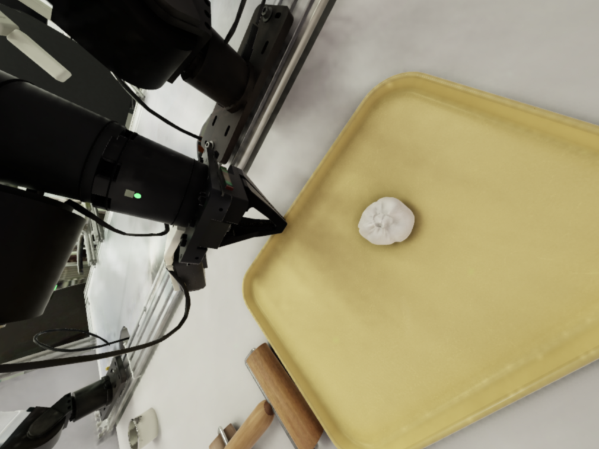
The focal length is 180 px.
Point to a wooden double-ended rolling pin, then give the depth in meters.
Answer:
[268,379], 0.205 meters

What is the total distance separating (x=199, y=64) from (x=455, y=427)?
0.387 m

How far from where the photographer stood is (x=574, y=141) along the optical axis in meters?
0.114

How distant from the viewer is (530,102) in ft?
0.425

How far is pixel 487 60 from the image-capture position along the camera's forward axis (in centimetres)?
14.3

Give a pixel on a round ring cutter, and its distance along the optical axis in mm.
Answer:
[141, 426], 376 mm

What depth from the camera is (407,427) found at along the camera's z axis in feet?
0.508

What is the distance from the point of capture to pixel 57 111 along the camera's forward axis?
0.310ft

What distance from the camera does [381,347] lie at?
16.8 cm

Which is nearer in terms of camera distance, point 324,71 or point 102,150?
point 102,150

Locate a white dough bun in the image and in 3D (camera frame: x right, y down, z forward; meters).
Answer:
[392, 218], at (0.072, -0.005, 0.144)

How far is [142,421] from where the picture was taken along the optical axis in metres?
0.382

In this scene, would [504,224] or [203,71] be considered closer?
[504,224]

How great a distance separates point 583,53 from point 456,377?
0.774 feet

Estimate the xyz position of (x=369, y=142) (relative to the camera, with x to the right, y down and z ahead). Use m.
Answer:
(0.068, -0.081, 0.180)

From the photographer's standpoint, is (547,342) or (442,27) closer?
(547,342)

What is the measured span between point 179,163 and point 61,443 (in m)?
0.917

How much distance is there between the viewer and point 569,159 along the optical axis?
11.7cm

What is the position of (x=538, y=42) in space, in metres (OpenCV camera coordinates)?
(0.167, -0.128, 0.129)

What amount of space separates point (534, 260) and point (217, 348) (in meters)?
0.386
